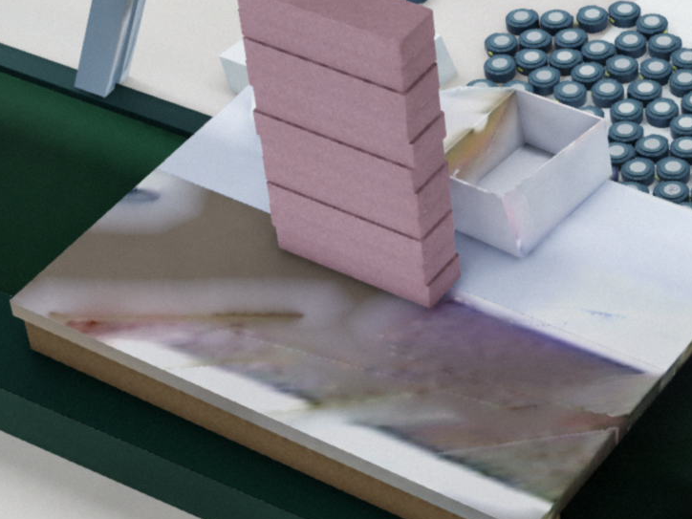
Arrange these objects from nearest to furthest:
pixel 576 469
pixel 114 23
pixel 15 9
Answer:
1. pixel 576 469
2. pixel 114 23
3. pixel 15 9

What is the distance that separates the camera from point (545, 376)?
1.949 metres

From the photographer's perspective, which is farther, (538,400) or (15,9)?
(15,9)

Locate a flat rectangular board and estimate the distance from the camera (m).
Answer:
[509, 439], 1.903 m

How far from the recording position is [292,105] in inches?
77.26

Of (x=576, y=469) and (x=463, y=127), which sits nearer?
(x=576, y=469)

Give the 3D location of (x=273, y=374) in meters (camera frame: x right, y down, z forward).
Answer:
(-0.055, 0.088, 1.980)

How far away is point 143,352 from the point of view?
2.013 metres

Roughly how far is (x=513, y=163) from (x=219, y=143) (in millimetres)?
255

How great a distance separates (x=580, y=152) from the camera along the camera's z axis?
6.776ft

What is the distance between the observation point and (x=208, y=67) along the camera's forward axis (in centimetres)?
238.5

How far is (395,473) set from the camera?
189.0 cm

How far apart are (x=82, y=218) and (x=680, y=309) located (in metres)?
0.559

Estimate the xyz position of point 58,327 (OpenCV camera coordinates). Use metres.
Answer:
(-0.228, 0.054, 2.053)

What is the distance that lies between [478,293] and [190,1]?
0.577m

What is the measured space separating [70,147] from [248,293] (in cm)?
35.1

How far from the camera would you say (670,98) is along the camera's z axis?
2265 millimetres

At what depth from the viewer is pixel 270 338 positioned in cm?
201.0
